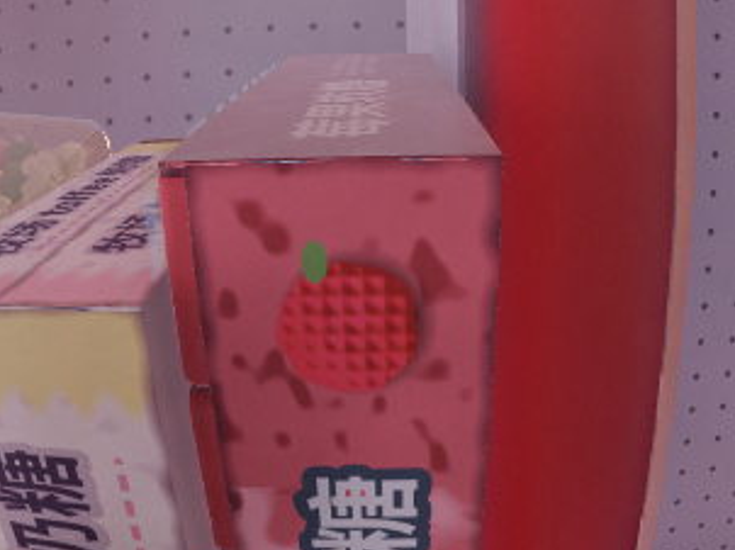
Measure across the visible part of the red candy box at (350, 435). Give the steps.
Actual size ≈ 3.9 cm
Edge pixels: (192, 435), (489, 435)
Size in pixels = 489 - 192 = 297 px
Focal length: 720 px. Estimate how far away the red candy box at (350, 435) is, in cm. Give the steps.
Depth = focal length * actual size / size in pixels = 720 * 3.9 / 297 = 9.5 cm
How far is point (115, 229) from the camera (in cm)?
10.6
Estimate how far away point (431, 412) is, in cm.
8.9
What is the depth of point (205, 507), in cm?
10.0
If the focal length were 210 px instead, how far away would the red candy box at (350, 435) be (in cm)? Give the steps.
Depth = focal length * actual size / size in pixels = 210 * 3.9 / 297 = 2.8 cm
